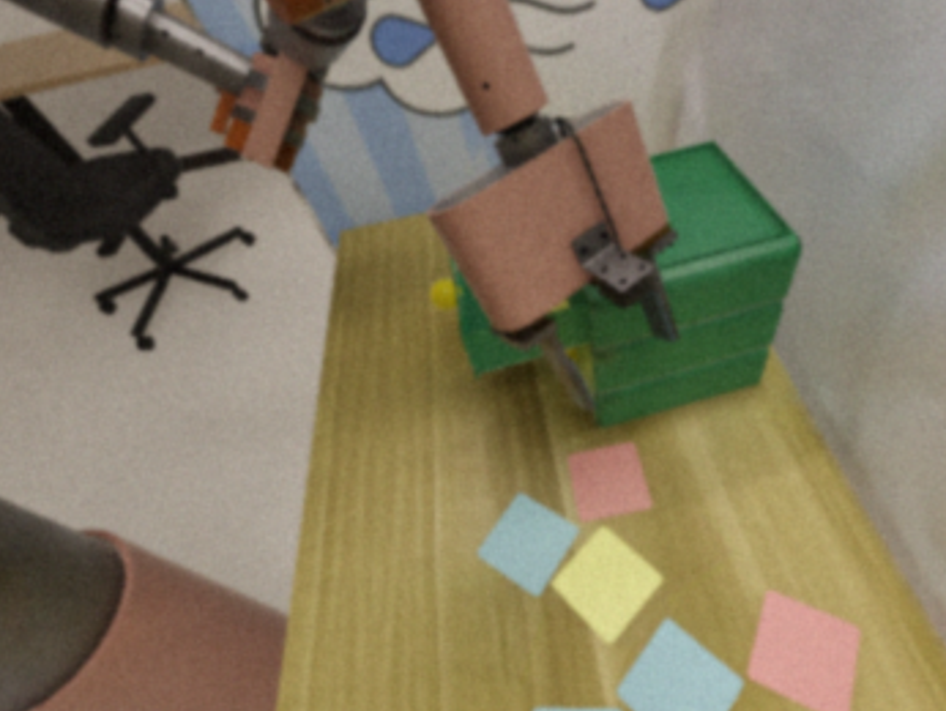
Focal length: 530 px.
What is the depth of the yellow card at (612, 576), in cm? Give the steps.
Actual size ~ 7.8 cm
Edge pixels: (579, 614), (635, 552)
Apparent size = sqrt((635 - 579)**2 + (614 - 552)**2) = 84 px
Distance from the camera = focal length * actual size / apparent size = 530 * 7.8 / 84 = 49.2 cm
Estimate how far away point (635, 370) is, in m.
0.53
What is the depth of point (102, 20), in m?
0.45
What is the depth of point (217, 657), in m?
0.60
